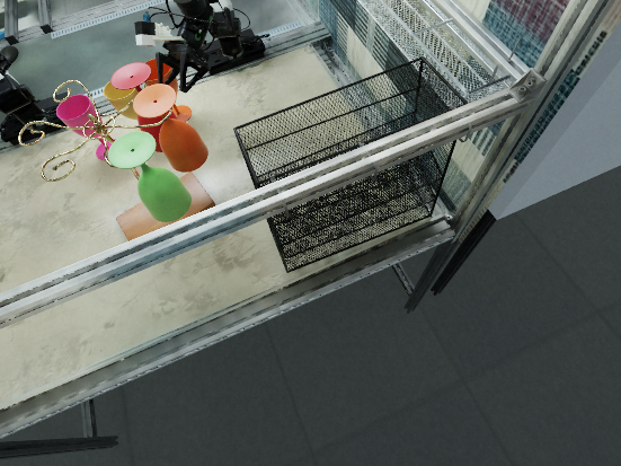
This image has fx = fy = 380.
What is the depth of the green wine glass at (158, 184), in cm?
67.6
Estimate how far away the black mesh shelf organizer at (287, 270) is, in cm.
67.2
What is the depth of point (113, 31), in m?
1.33
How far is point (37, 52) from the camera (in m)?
1.31
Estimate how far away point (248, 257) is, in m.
0.85
